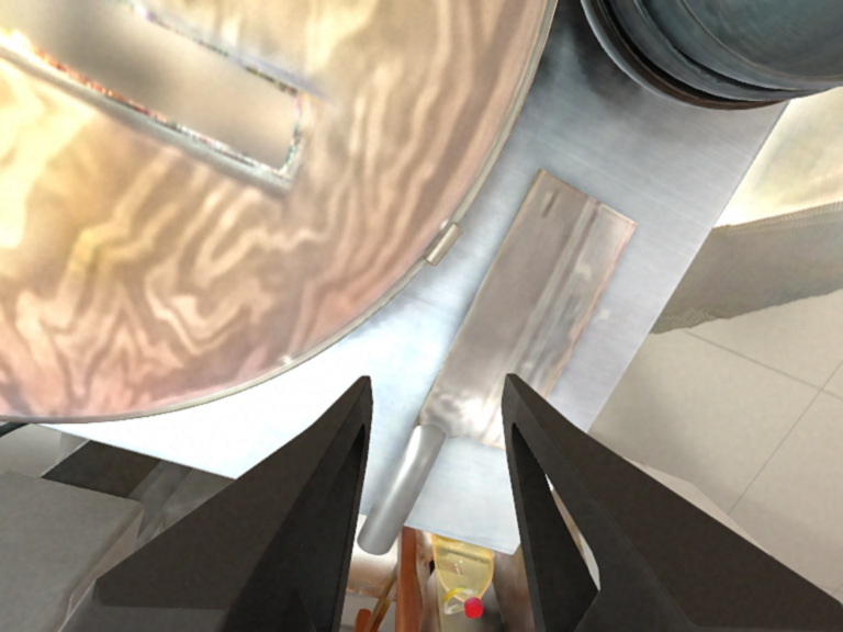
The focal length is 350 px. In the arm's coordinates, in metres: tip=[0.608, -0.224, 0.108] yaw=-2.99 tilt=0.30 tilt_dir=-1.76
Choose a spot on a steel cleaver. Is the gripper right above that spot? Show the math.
Steel cleaver: pixel (543, 273)
Going straight down, the gripper lands at: (411, 291)
Offset right in the picture ≈ 0.096 m
Offset up in the picture ≈ 0.014 m
Picture right, in the arm's axes = (cos(yaw), sin(yaw)) = (cos(-2.99), sin(-2.99)) = (-0.989, -0.151)
Picture up, in the arm's axes = (-sin(yaw), cos(yaw)) = (0.151, -0.989)
Move = offset right × picture right + offset up × picture up = 0.096 × (-0.989, -0.151) + 0.014 × (0.151, -0.989) = (-0.093, -0.028) m
New position = tip + move = (0.608, -0.224) + (-0.093, -0.028) = (0.515, -0.252) m
Distance to move = √((-0.093)² + (-0.028)²) = 0.097 m
Lined up (within 0.02 m)? 0.097 ≥ 0.02, so no
